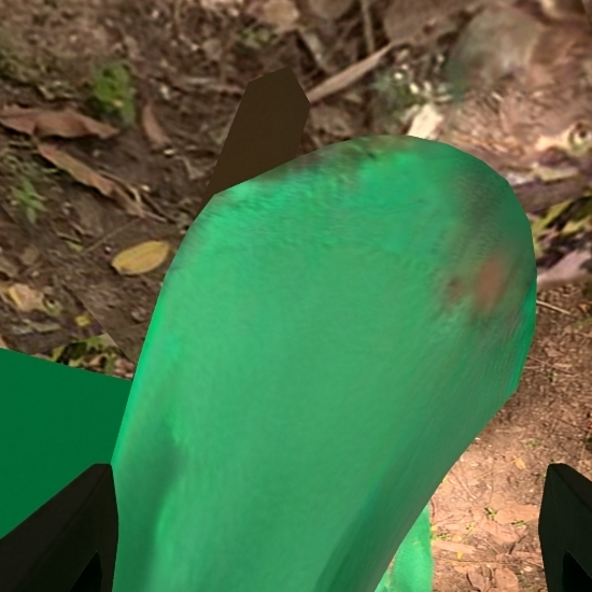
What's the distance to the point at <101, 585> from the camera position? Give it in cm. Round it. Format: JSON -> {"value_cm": 15}
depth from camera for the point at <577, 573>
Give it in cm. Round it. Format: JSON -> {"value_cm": 15}
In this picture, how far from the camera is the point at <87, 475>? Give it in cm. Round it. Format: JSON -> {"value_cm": 15}
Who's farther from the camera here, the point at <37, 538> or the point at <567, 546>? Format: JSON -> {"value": "point at <567, 546>"}
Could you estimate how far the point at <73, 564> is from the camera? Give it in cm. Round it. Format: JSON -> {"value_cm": 13}
